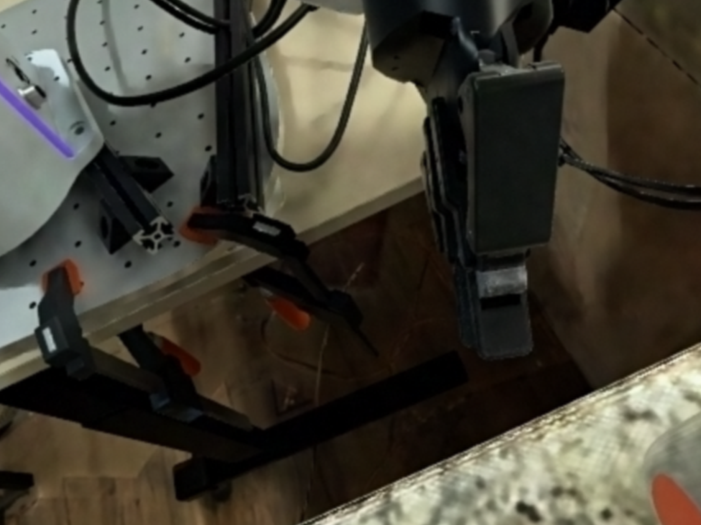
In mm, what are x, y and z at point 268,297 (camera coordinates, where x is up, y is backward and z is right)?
(-37, -445, -75)

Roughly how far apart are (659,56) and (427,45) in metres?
0.299

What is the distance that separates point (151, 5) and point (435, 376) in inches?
29.72

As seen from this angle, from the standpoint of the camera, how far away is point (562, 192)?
0.639m

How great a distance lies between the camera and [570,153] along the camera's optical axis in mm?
334

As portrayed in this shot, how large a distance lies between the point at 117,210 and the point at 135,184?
24 mm

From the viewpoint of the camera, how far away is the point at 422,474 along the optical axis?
0.571 ft

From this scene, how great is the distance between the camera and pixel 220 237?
34.4cm

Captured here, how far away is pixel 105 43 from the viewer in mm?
520

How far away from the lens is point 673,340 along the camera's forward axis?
20.04 inches

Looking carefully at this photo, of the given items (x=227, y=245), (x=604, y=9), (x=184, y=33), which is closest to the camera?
(x=604, y=9)

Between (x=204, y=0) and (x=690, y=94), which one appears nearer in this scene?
(x=690, y=94)

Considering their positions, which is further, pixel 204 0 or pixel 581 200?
pixel 581 200

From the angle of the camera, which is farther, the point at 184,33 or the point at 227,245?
the point at 184,33

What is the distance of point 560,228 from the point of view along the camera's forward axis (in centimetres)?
68.8

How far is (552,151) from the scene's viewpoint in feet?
0.493

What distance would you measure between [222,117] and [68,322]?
184 mm

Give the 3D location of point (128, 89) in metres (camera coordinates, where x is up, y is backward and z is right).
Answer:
(0.154, -0.470, -0.202)

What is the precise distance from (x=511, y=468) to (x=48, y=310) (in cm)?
31.0

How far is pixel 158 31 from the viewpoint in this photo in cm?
50.4

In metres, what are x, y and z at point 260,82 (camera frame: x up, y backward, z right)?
(0.136, -0.392, -0.068)

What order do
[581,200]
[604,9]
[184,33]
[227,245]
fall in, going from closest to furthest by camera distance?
[604,9] → [227,245] → [184,33] → [581,200]

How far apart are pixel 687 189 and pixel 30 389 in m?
0.620
